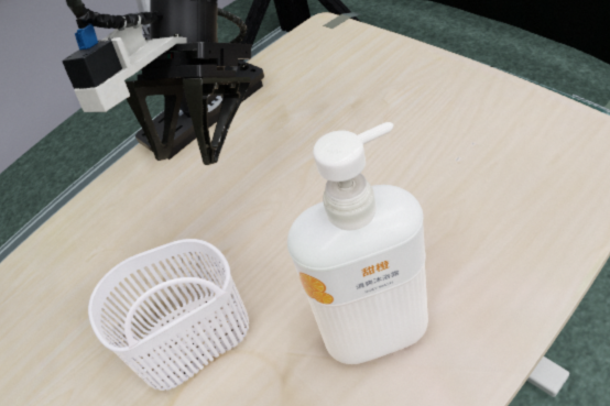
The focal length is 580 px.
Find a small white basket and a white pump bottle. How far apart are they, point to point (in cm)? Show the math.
Small white basket: at (146, 344), depth ~ 48.2 cm
White pump bottle: at (371, 296), depth ~ 44.4 cm
Difference in the image plane ~ 19.6 cm
Depth difference = 48.2 - 44.4 = 3.8 cm
Total distance = sqrt(difference in the image plane**2 + depth difference**2) = sqrt(19.6**2 + 3.8**2) = 20.0 cm
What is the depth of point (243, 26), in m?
0.767
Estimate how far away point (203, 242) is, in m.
0.527
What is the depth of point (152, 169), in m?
0.750
